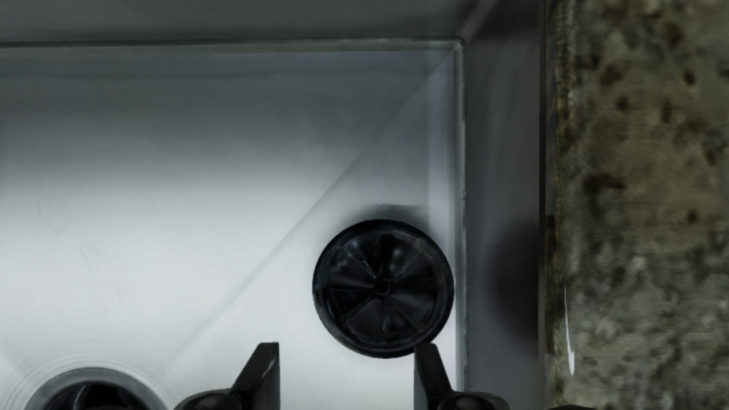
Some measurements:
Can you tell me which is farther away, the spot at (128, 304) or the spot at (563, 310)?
the spot at (128, 304)
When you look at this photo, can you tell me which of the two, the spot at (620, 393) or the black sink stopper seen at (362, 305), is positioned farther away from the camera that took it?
the black sink stopper seen at (362, 305)
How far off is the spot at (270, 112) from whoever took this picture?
around 31.8cm
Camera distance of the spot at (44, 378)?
around 33.7cm
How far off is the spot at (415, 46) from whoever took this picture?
around 31.1cm
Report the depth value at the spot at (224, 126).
around 31.9cm
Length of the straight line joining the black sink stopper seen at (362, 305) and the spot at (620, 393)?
around 16.4cm
